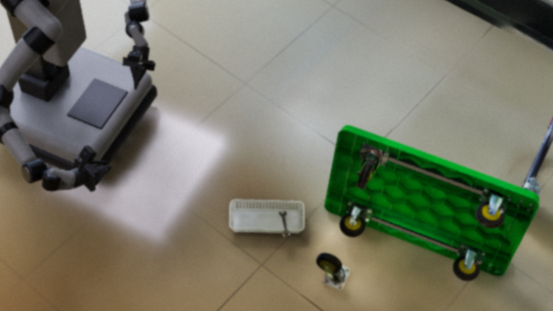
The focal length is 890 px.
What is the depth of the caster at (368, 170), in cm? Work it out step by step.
True size: about 14.6 cm
Opposite edges: (362, 188), (376, 147)
Apparent size = sqrt((376 - 362)^2 + (188 - 147)^2) = 43 px
Depth = focal length * true size / apparent size = 890 * 14.6 / 43 = 302.2 cm
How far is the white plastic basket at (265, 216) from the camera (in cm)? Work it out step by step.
True size: about 27.9 cm
Opposite edges: (229, 215), (304, 217)
Apparent size = sqrt((304 - 229)^2 + (217 - 215)^2) = 75 px
Depth = focal length * true size / apparent size = 890 * 27.9 / 75 = 331.1 cm
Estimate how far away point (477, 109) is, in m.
3.67
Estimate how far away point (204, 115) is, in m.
3.60
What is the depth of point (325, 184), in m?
3.43
